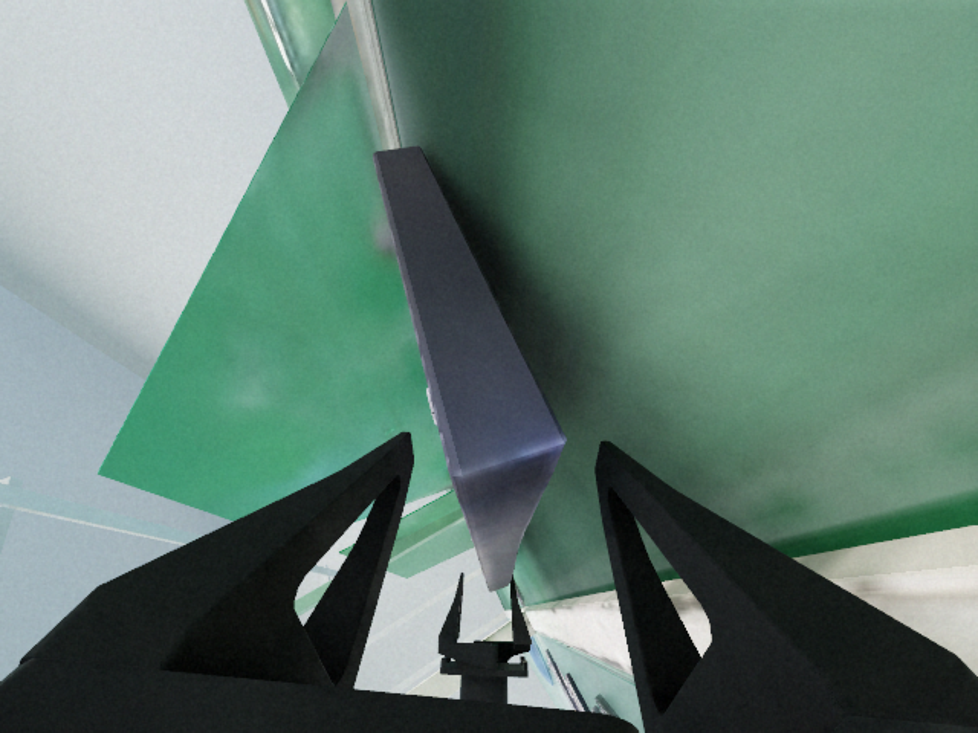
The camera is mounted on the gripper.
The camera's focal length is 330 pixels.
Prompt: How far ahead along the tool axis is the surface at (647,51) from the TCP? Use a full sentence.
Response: The surface at (647,51) lies ahead of the gripper tips, along the gripper axis, by 0.7 cm.

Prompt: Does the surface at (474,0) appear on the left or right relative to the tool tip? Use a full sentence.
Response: For alignment with the surface at (474,0), the direction of travel is left.

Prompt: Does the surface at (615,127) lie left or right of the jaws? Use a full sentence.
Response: In this image, the surface at (615,127) sits on the gripper's right.

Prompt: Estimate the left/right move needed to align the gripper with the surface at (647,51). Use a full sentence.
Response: In the left-right direction, the surface at (647,51) is displaced from the claw by 2.8 cm right.

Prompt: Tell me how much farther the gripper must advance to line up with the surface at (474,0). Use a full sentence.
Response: Along where the gripper points, the separation between its tips and the surface at (474,0) is 6.8 cm.

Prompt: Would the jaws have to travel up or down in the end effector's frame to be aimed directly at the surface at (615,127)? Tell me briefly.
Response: Go up.

